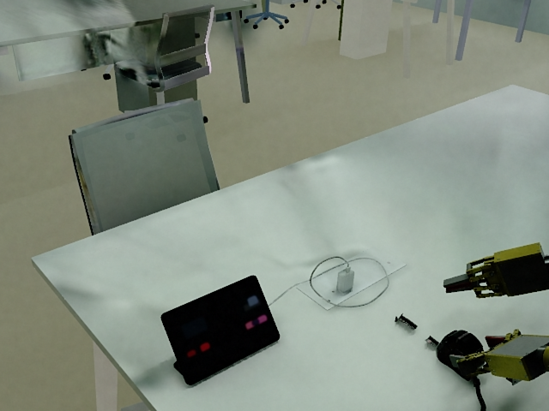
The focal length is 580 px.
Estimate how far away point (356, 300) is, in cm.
136.7
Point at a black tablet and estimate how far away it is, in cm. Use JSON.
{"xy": [209, 345], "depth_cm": 116.1}
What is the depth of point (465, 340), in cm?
114.1
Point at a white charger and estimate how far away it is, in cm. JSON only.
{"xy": [343, 281], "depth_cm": 136.6}
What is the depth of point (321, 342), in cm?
124.3
